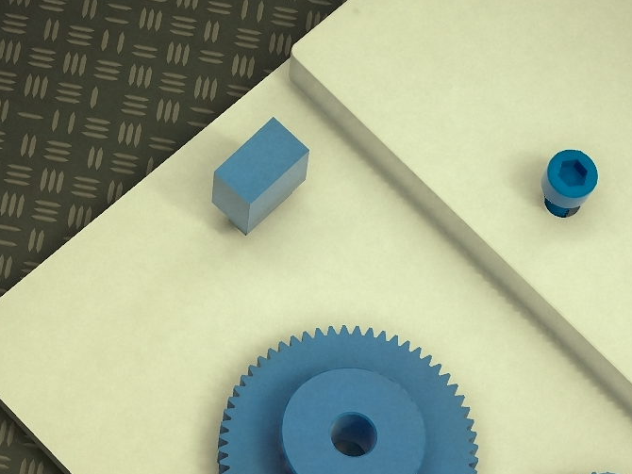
Operator: What distance is the small blue cylinder at column 571, row 172 from the camera at?
A) 584 mm B) 268 mm C) 123 mm D) 1275 mm
Robot: A
Operator: Is the blue block at column 284, row 170 less than 1000 mm away from where the picture was taken?
A) Yes B) No
Robot: A
Operator: Depth of the spot at column 32, row 9 from the viewer?
A) 1282 mm B) 626 mm C) 896 mm D) 437 mm
Robot: B
Operator: The blue block at column 284, row 170 to the spot at column 70, row 119, how far?
A) 69 mm B) 110 mm C) 176 mm D) 43 mm
Robot: A
Operator: Is the spot at column 20, row 422 more than 900 mm from where the picture was taken?
A) No B) Yes
Robot: A
Operator: What's the straight distance from the spot at column 20, row 422 over to the small blue cylinder at column 571, row 172?
A) 148 mm B) 221 mm C) 99 mm
Robot: A
Operator: How far does the spot at column 101, row 176 lie from the point of view of this shot?
A) 1160 mm B) 609 mm
Robot: B
Operator: In this picture, how far from the camera is the spot at column 424, row 280?
A) 932 mm B) 596 mm
Robot: B
